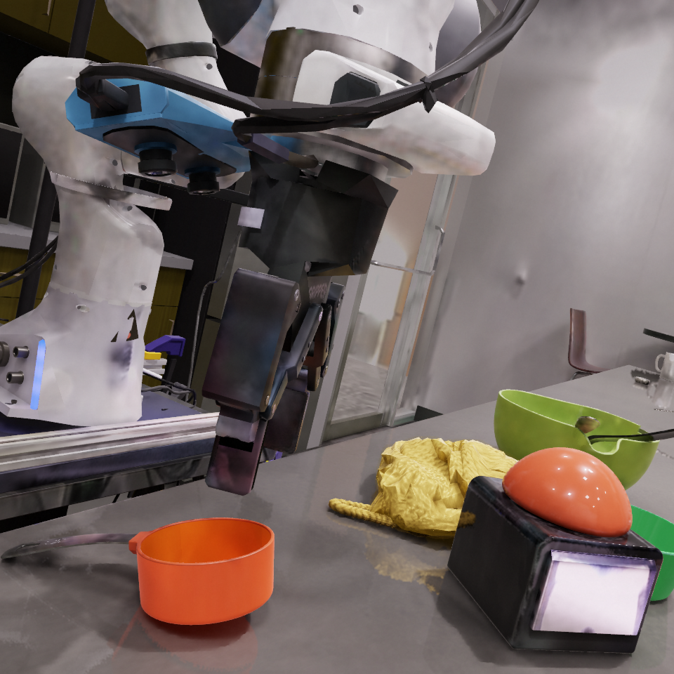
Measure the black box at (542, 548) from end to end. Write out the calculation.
Real size ≈ 14.0 cm
Edges: (457, 526), (657, 578)
Apparent size = √((657 - 457)² + (578 - 526)²) = 207 px
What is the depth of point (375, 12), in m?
0.333
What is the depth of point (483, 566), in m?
0.496
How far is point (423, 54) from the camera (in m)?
0.350
